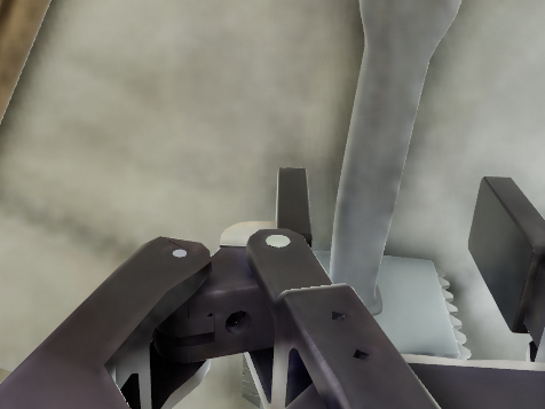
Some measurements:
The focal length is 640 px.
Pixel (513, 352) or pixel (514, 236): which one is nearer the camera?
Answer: pixel (514, 236)
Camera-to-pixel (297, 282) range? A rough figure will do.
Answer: approximately 4 in
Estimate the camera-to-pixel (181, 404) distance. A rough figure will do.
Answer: approximately 7 in
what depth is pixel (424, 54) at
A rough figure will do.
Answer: approximately 5 in
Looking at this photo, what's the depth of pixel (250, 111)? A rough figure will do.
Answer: approximately 7 in
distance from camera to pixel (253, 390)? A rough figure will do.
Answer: approximately 7 in
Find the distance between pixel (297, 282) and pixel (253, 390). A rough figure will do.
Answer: approximately 3 in
